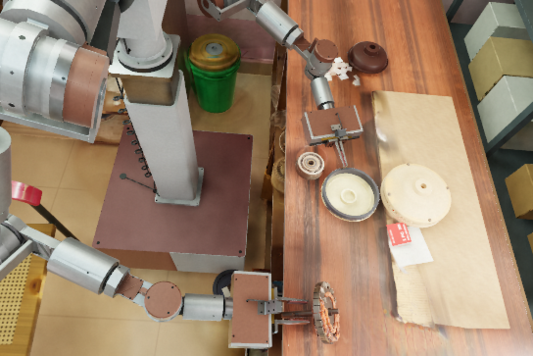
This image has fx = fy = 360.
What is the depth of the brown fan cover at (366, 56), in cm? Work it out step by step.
Physical span ≈ 13.3 cm
Edge pixels: (354, 44), (382, 71)
Apparent span = √((382 − 354)² + (71 − 44)²) = 39 px
Distance = focal length × physical span ÷ apparent span = 360 × 13.3 ÷ 39 = 122.8 cm
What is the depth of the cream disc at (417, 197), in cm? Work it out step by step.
Physical span ≈ 18.1 cm
Edge pixels: (390, 170), (440, 220)
Apparent span = √((440 − 390)² + (220 − 170)²) = 71 px
Distance = focal length × physical span ÷ apparent span = 360 × 18.1 ÷ 71 = 91.8 cm
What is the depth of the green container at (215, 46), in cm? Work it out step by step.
Physical span ≈ 24.9 cm
Edge pixels: (189, 52), (240, 52)
Apparent span = 240 − 189 = 51 px
Distance = focal length × physical span ÷ apparent span = 360 × 24.9 ÷ 51 = 175.8 cm
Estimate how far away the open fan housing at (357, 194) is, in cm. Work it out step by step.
Physical span ≈ 15.7 cm
Edge pixels: (321, 194), (379, 194)
Apparent span = 379 − 321 = 58 px
Distance = focal length × physical span ÷ apparent span = 360 × 15.7 ÷ 58 = 97.4 cm
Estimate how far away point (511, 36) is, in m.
1.619
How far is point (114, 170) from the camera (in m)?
1.522
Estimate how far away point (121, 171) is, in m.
1.522
